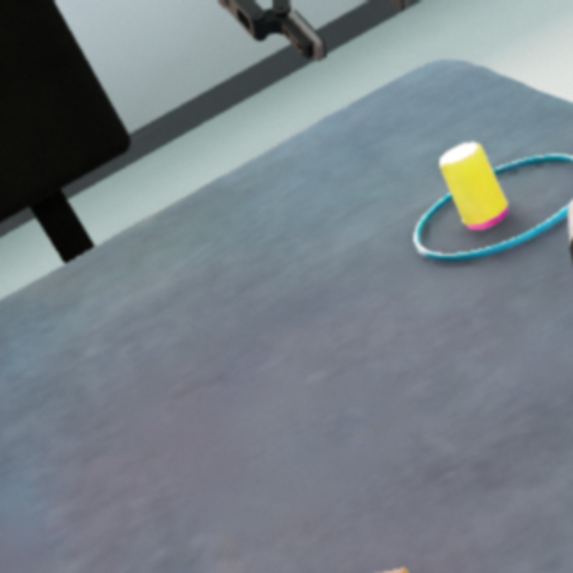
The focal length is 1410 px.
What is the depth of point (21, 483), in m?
1.031
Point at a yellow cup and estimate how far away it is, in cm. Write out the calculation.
Location: (475, 167)
Endpoints: (455, 146), (488, 220)
Apparent size = √((488 - 455)² + (220 - 146)²) = 81 px
Physical size ≈ 6.1 cm
Distance = focal length · physical size / apparent size = 1410 · 6.1 / 81 = 106.2 cm
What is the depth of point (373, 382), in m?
0.936
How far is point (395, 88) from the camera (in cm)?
142.7
